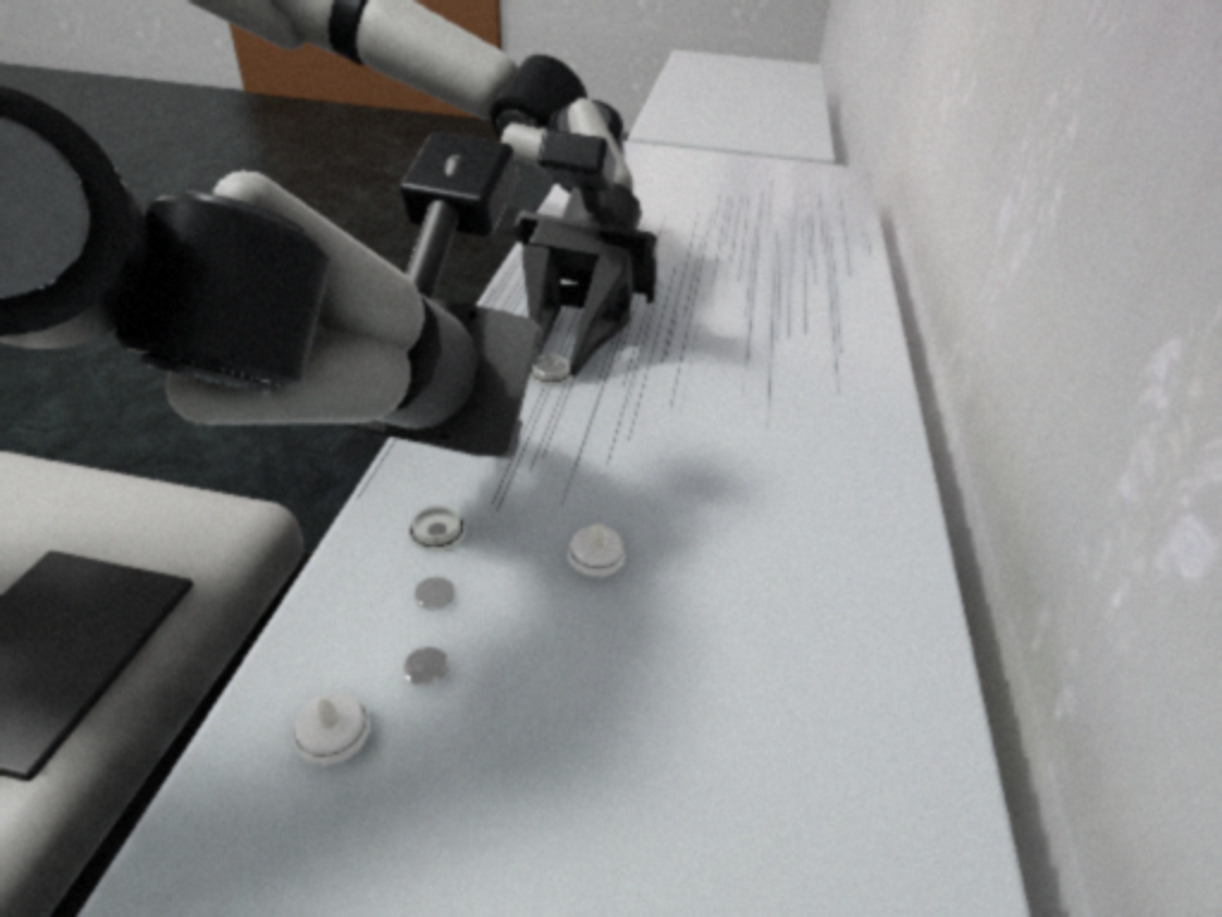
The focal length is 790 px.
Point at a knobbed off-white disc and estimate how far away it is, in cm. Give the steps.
Pixel: (597, 550)
Edges: (568, 549), (624, 549)
Size in the image = 624 - 568 = 56 px
True size: about 2.9 cm
Depth = focal length * true size / size in the image = 790 * 2.9 / 56 = 40.9 cm
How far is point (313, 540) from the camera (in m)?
1.033
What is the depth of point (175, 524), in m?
0.784
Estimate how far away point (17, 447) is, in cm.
114.3
